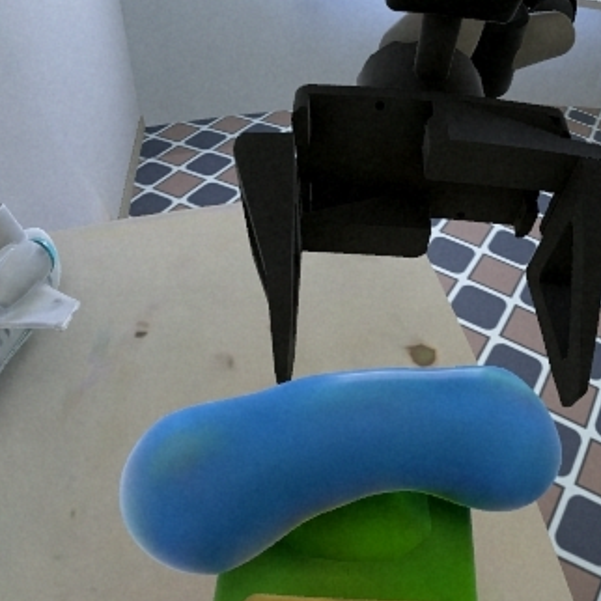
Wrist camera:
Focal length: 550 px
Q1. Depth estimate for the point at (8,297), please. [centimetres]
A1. 24.9cm

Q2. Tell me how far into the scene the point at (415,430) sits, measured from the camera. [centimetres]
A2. 8.2cm

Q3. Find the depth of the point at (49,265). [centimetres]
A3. 28.0cm

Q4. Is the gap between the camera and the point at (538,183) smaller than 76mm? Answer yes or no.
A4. no

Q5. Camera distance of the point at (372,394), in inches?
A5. 3.3in

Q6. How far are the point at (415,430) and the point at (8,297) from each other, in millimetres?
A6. 236mm

